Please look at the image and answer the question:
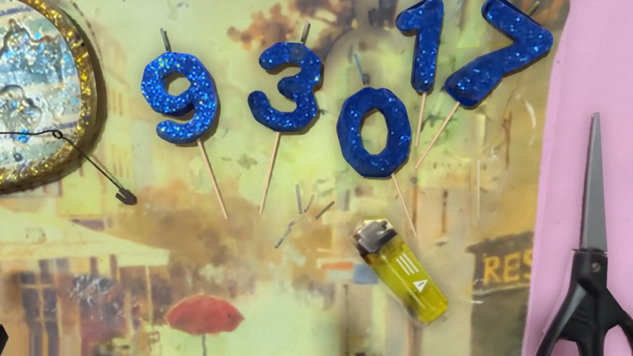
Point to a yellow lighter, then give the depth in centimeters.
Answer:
(410, 294), 34.4 centimeters

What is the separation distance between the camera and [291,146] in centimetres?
33.2

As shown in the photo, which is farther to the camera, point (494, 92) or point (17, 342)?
point (17, 342)

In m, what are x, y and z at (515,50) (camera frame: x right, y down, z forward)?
(0.116, -0.074, 0.310)

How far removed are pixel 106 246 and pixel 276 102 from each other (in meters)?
0.15

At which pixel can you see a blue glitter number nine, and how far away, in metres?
[171, 104], 0.317 metres

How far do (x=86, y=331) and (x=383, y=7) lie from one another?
11.24 inches

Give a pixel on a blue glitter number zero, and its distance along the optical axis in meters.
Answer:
(398,115), 0.319 meters

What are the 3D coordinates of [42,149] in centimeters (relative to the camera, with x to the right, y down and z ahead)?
(-16.7, -1.8, 32.6)

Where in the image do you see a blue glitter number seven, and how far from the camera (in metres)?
(485, 65), 0.312 metres

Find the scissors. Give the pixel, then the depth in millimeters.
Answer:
(579,298), 346 millimeters

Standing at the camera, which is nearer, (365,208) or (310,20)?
(310,20)

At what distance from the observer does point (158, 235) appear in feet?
1.13

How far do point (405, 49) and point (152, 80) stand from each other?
0.15 metres

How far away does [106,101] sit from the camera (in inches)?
12.88

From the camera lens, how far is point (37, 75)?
0.32m

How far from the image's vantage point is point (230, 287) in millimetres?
352

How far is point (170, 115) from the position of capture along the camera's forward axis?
0.33m

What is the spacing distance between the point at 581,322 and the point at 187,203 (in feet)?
0.88

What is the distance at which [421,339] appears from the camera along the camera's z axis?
14.14 inches

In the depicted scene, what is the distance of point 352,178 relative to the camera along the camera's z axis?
0.34 m
